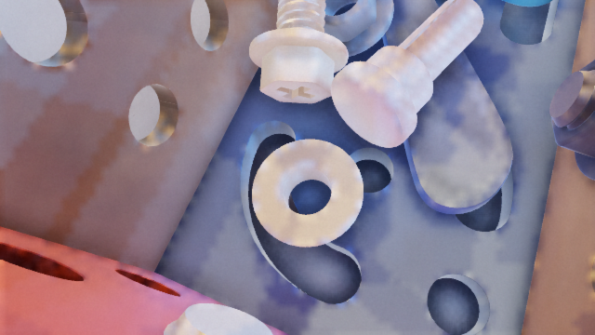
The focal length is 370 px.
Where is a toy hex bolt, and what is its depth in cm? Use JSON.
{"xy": [290, 71], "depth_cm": 11.1}
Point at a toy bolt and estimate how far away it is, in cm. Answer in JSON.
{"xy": [375, 100], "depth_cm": 9.7}
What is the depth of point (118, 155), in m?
0.097
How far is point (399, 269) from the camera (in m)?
0.108
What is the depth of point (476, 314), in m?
0.114
